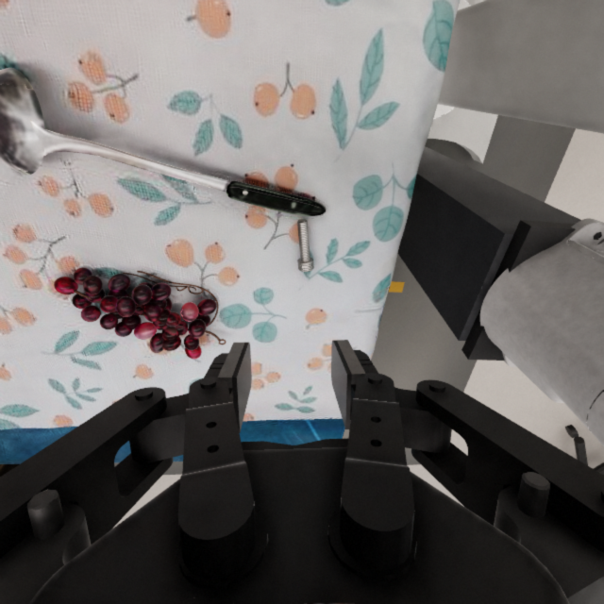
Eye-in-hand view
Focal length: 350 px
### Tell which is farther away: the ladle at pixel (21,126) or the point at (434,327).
The point at (434,327)

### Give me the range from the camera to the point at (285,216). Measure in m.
0.32m

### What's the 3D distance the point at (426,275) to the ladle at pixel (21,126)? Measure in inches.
19in

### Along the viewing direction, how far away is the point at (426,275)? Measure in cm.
52cm

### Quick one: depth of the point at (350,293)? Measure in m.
0.37m

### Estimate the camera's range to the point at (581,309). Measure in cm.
29cm

